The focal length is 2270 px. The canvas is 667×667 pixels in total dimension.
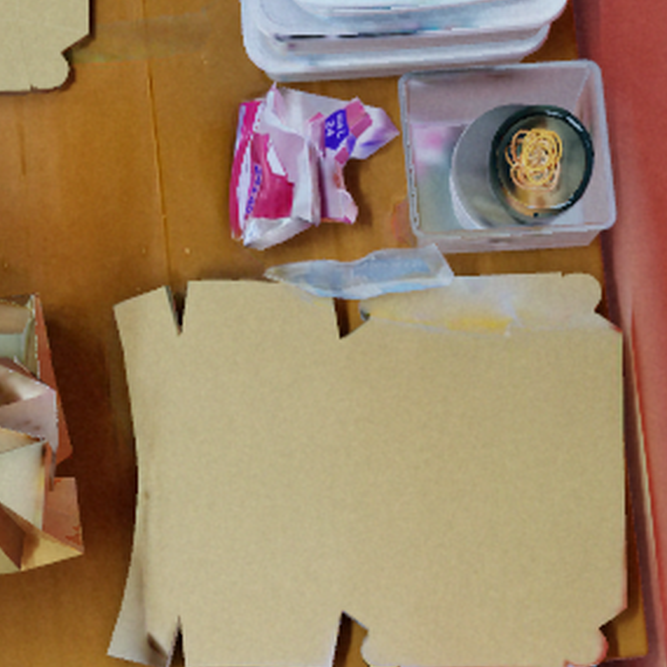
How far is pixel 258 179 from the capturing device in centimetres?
154.2

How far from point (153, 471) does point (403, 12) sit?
346 millimetres

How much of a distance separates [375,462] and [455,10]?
0.992ft

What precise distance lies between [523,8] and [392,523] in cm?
34.8

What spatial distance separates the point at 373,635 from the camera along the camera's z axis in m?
1.497

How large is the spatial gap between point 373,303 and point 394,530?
0.155 metres

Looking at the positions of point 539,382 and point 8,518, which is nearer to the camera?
point 8,518

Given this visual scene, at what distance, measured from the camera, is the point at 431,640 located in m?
1.495

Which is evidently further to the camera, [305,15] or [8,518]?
[305,15]

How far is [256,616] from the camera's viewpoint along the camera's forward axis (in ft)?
4.925

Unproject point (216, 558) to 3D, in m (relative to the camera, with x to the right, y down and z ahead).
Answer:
(-0.078, 0.150, 1.508)

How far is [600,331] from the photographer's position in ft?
5.034

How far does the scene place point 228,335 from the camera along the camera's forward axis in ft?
5.040

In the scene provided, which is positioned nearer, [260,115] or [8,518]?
[8,518]

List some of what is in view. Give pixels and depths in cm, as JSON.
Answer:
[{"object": "pink plastic bag", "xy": [296, 150], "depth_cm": 152.4}]

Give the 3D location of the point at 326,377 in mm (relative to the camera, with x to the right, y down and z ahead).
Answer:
(-5, 30, 1530)

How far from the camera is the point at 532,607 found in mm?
1499

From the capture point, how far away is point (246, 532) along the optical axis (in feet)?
4.958
